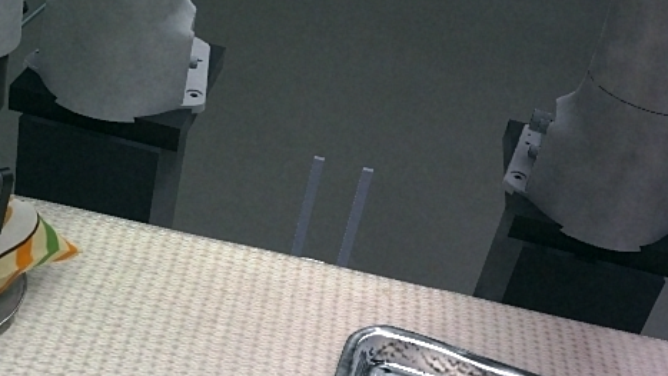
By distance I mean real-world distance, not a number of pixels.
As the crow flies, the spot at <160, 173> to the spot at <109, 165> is 5.3 cm.
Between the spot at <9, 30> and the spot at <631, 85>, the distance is 54.0 cm.
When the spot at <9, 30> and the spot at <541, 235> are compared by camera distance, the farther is the spot at <541, 235>.
